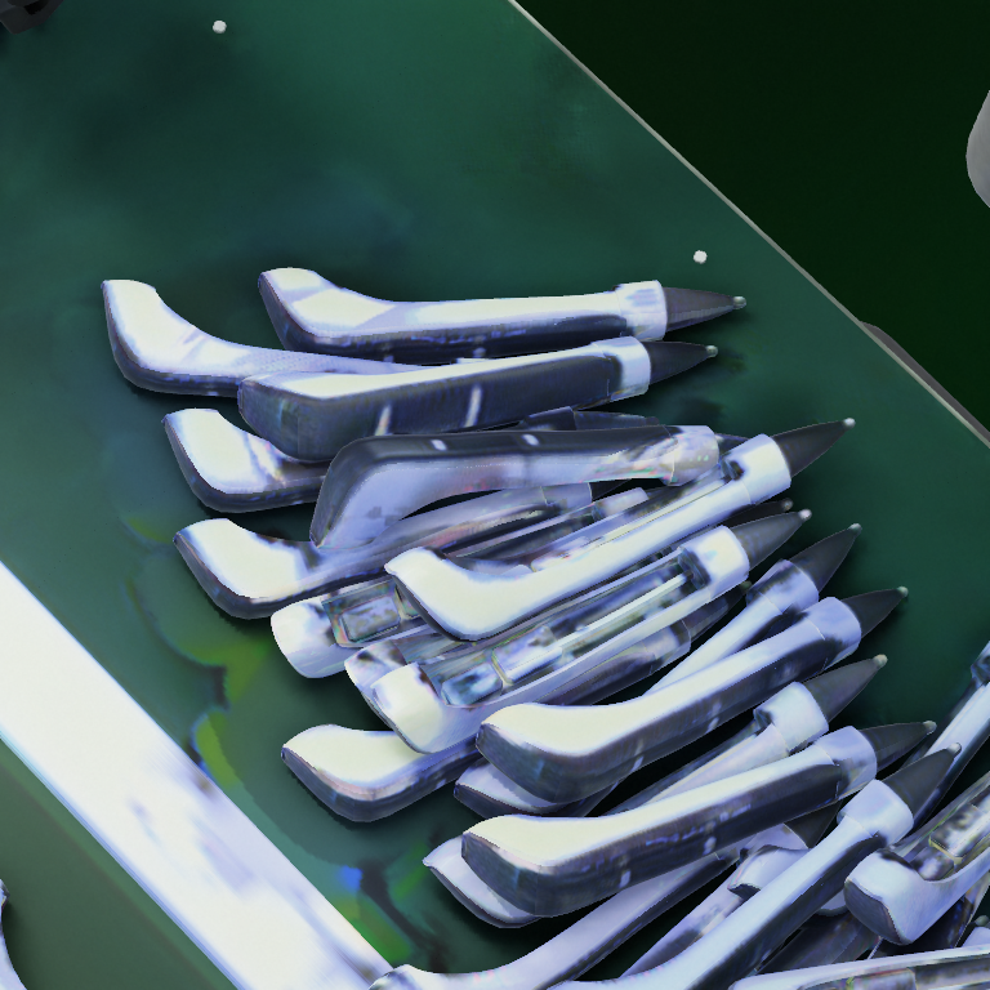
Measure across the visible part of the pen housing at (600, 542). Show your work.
Physical size ~ 14.8 cm
Edges: (412, 605), (789, 481)
Apparent size = sqrt((789 - 412)**2 + (605 - 481)**2) = 397 px
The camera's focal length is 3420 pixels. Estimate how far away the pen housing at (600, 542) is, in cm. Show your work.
Distance = focal length * physical size / apparent size = 3420 * 14.8 / 397 = 127.5 cm
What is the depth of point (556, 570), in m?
1.22
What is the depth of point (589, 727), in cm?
118.3
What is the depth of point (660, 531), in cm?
123.1
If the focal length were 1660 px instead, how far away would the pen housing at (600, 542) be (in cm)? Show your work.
Distance = focal length * physical size / apparent size = 1660 * 14.8 / 397 = 61.9 cm
